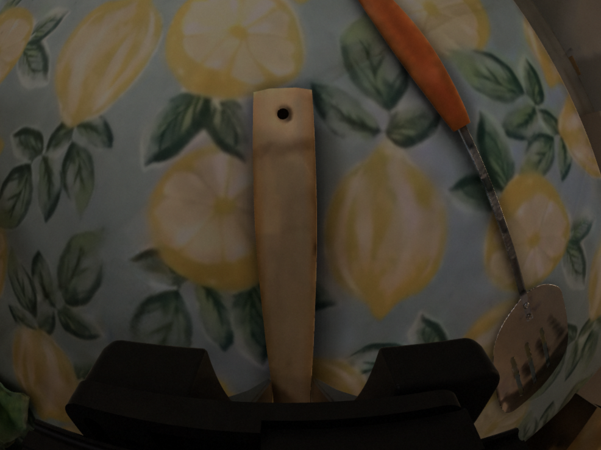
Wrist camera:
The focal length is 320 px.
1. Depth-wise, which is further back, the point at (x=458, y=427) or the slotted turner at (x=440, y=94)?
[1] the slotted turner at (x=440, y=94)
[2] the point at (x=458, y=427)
1
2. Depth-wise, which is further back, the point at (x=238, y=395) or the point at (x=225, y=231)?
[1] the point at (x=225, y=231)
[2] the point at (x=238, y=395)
1
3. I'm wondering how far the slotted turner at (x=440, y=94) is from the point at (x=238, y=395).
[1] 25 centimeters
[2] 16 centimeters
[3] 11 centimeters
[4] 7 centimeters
2
